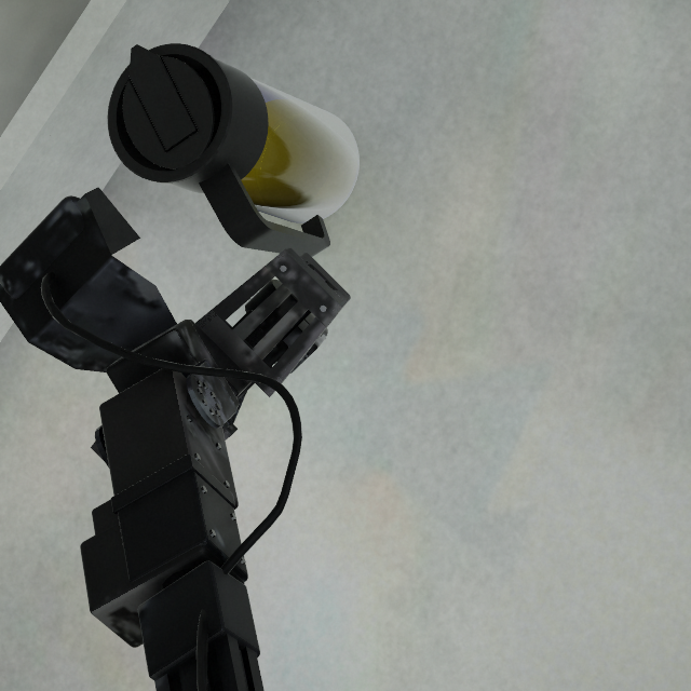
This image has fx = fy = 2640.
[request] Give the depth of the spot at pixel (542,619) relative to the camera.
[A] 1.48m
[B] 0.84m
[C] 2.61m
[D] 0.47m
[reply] A
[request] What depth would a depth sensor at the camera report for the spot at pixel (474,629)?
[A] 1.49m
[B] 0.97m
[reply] A
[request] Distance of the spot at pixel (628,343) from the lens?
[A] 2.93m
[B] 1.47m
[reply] B
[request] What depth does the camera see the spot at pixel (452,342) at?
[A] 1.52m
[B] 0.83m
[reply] A
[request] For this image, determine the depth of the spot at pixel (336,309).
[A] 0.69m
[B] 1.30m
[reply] B
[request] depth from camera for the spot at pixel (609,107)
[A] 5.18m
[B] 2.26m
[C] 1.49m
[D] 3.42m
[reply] C
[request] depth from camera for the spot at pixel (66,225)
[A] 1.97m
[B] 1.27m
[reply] B
